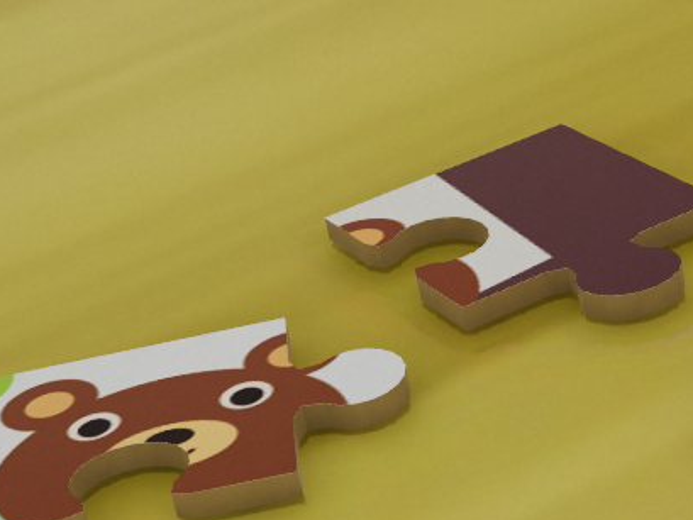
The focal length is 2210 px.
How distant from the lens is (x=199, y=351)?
0.207 m

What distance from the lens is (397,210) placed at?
22.7 cm

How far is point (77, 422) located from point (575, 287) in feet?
0.158

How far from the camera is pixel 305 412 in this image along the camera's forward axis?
194 millimetres

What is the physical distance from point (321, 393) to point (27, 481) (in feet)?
0.088

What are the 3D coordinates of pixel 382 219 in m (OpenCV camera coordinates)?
(0.004, -0.004, 0.226)

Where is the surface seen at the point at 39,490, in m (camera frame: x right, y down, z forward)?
(-0.026, 0.020, 0.189)

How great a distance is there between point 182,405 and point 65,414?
0.45 inches

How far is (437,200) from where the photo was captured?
0.227 m

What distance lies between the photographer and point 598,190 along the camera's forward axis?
0.221m

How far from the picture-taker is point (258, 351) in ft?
0.671

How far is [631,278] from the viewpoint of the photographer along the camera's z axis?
20.3cm

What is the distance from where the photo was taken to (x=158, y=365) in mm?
206

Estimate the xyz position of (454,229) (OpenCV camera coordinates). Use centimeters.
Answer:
(1.1, -0.3, 22.3)

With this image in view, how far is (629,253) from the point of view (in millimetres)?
207
